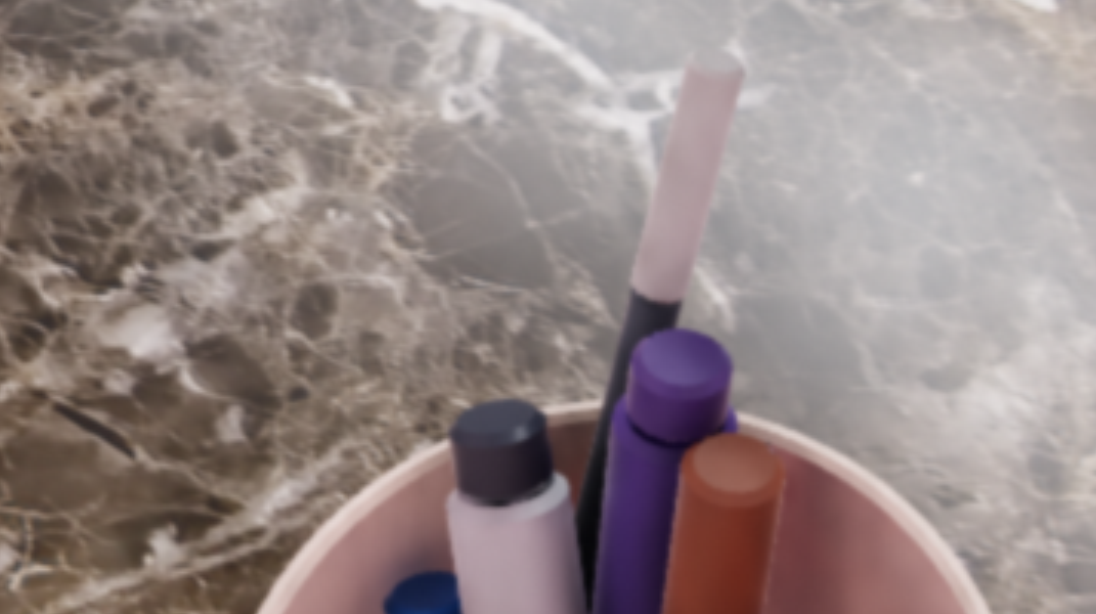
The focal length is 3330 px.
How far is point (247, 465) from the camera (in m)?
0.53
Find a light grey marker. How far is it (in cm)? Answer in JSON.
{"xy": [532, 532], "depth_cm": 39.6}
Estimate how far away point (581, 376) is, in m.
0.54
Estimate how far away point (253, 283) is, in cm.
55.4
